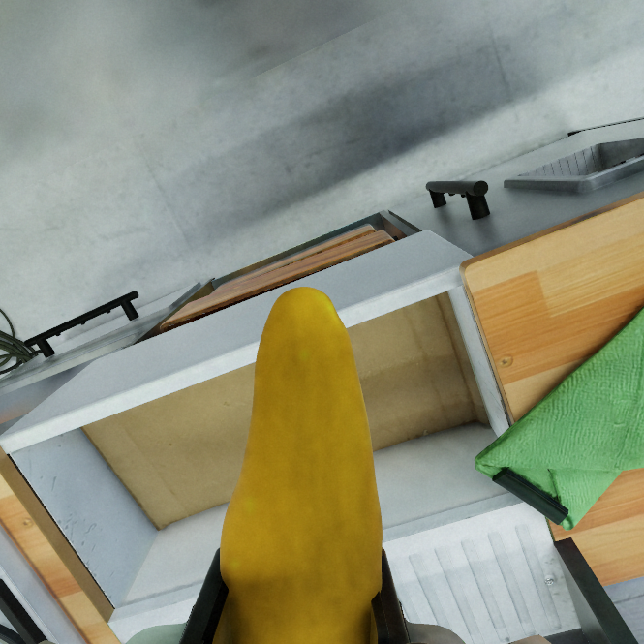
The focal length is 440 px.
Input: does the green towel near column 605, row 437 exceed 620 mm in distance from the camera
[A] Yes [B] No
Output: [B] No
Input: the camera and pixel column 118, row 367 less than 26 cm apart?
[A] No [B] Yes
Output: [A] No
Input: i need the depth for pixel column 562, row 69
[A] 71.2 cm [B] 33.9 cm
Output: [A] 71.2 cm
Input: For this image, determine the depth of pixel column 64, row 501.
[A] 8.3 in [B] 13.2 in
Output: [B] 13.2 in
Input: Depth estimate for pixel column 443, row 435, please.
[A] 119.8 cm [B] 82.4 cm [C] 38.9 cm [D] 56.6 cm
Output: [C] 38.9 cm
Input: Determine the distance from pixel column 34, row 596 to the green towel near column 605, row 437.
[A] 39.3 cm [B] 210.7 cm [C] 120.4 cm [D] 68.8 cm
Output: [A] 39.3 cm
